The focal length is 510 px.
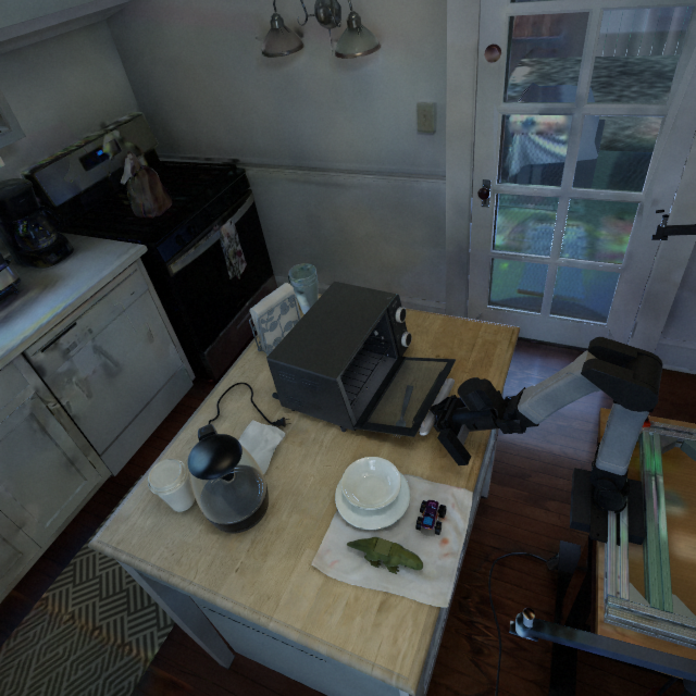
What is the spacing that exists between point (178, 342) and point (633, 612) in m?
2.242

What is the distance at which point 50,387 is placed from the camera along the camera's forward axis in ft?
6.534

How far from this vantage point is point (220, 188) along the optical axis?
2583mm

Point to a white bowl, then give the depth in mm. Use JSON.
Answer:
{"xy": [381, 475], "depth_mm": 1207}

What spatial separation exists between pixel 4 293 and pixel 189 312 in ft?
2.512

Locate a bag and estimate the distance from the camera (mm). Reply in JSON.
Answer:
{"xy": [150, 198], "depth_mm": 2301}

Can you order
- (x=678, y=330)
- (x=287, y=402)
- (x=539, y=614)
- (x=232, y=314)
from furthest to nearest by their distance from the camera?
(x=232, y=314) → (x=678, y=330) → (x=539, y=614) → (x=287, y=402)

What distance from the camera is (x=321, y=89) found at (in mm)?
2358

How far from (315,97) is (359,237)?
74.0 centimetres

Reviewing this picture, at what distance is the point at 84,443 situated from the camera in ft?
7.222

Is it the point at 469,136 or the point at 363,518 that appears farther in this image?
the point at 469,136

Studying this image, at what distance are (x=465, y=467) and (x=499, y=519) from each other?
1003 mm

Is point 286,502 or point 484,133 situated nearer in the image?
point 286,502

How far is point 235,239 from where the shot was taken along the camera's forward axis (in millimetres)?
2651

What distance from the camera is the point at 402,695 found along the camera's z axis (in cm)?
102.4

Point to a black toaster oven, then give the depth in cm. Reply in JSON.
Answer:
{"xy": [344, 331], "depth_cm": 132.5}

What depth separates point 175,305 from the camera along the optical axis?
8.184ft

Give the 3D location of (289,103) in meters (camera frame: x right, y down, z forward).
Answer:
(-0.281, -1.179, 2.469)

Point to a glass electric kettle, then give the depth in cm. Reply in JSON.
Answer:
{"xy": [244, 499], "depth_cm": 109.2}

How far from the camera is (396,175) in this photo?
2478mm

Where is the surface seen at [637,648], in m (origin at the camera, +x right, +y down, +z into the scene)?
(0.352, 0.366, 0.621)

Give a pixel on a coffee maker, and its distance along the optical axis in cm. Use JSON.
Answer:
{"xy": [23, 202], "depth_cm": 207.3}
